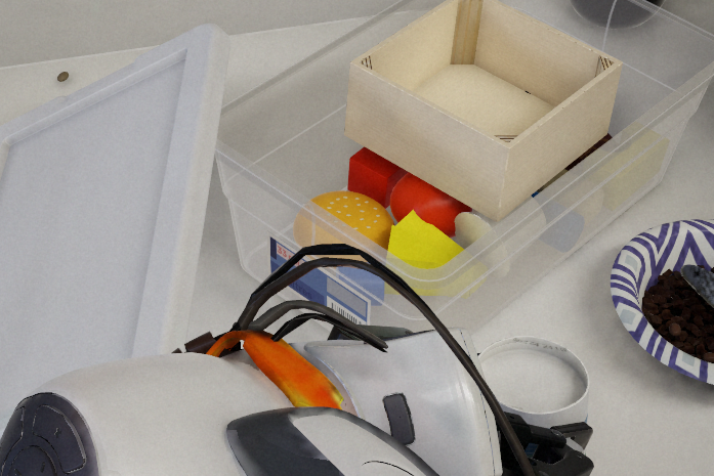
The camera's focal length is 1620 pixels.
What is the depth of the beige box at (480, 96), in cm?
109.7
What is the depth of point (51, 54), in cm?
123.8
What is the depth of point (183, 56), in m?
1.073
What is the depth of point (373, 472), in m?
0.567
